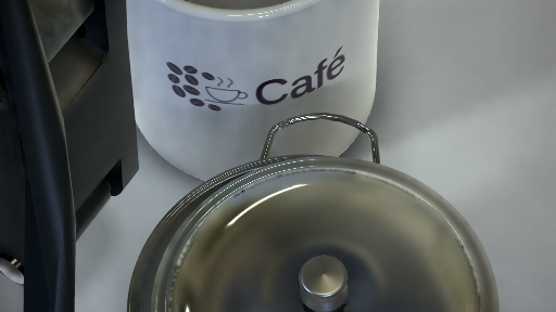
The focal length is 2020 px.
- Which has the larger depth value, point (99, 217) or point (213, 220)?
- Point (99, 217).
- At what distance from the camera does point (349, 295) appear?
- 53.6 centimetres.
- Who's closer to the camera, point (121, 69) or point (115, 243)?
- Point (121, 69).
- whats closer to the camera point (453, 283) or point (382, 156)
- Point (453, 283).
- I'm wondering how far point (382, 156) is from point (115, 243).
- 9.0 centimetres.
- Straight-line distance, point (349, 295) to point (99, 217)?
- 13.1 centimetres.
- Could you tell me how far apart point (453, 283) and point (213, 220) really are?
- 6.8 centimetres.
